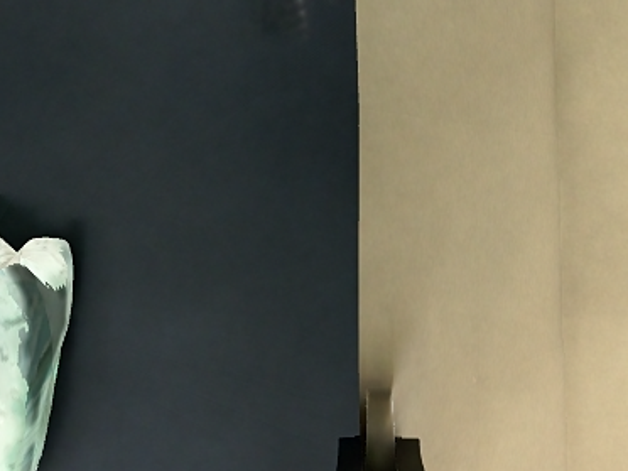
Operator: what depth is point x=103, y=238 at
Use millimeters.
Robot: 299 millimeters
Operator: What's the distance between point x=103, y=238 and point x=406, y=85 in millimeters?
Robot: 205 millimeters
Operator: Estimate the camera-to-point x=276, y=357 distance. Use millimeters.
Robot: 291 millimeters
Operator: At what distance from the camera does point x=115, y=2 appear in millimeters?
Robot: 286 millimeters
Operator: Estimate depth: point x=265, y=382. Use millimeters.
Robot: 293 millimeters
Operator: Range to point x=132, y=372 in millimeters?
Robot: 304 millimeters
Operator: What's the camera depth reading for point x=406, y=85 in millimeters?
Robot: 171 millimeters
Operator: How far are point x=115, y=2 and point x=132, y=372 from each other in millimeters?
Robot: 210 millimeters
